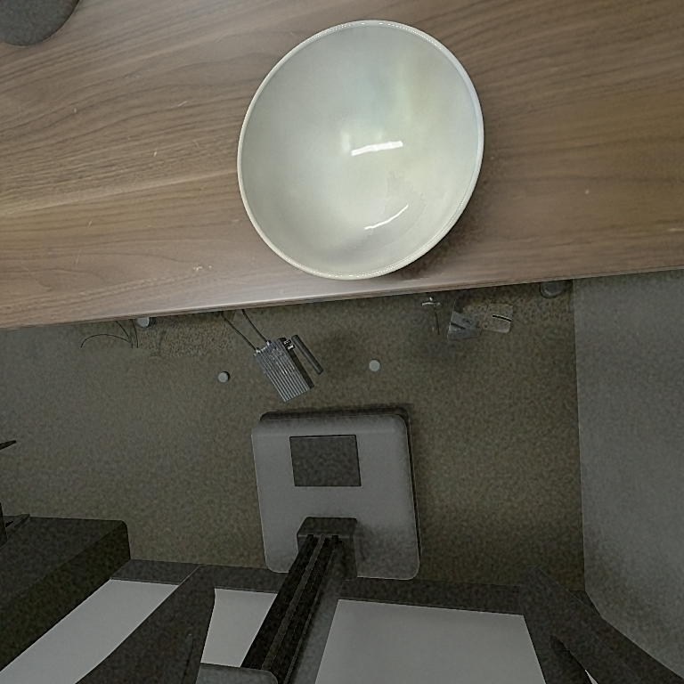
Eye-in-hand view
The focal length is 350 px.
What's the depth of point 337,36 in this frame? Report lengths in cm. No need to be exact. Say it as you would aloud.
Twenty centimetres
In terms of distance from the camera, does point 499,611 exceed the white bowl located at 393,143?
Yes
How far from the camera would you say point 240,151 is? Report lengths in cm. No need to be exact. Say it as you would aloud.
Twenty-one centimetres
Give me the range from the camera to point 568,609. Report lengths in cm. No need to be exact. Say it as you would aloud.
Eight centimetres
what's the real distance the white bowl located at 393,143 to point 217,150
Report lengths in cm. No need to be exact. Say it as you would aloud.
Fourteen centimetres
Hey, which is nearer the camera, point 422,405 or point 217,150?
Point 217,150
Point 96,547 — depth? Report lengths in cm. No need to be exact. Say it as you would aloud.
One hundred twenty-six centimetres
